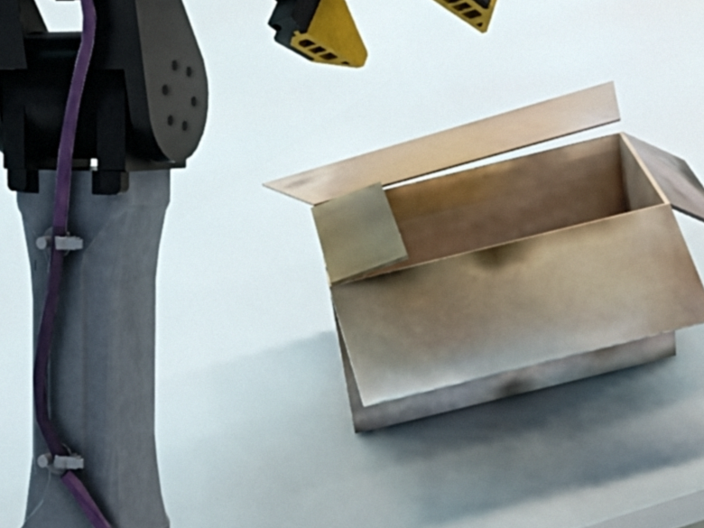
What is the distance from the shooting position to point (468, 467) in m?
1.02

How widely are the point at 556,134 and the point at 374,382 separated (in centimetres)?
24.9

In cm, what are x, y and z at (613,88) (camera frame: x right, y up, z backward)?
(19.4, 13.0, -115.7)

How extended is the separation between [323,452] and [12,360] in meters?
0.30

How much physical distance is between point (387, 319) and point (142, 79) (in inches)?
12.99

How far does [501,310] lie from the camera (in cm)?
98.6

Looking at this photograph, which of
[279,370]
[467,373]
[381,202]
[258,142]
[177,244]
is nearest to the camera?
[467,373]

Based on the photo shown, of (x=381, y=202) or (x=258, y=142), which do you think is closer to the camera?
(x=381, y=202)

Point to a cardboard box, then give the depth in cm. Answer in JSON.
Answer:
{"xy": [569, 273], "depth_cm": 99.6}

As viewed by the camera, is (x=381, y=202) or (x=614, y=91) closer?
(x=381, y=202)

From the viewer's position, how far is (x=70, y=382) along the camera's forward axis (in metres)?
0.74

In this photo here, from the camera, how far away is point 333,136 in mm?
1448

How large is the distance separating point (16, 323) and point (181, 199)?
0.21 metres

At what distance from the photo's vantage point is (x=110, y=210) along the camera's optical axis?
0.72 m

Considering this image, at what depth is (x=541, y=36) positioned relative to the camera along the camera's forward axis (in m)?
1.56

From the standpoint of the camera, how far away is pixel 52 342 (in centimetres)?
73.8

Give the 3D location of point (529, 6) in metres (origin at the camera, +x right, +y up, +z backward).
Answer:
(0.185, 0.268, -1.624)

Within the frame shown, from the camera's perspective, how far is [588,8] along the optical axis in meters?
1.60
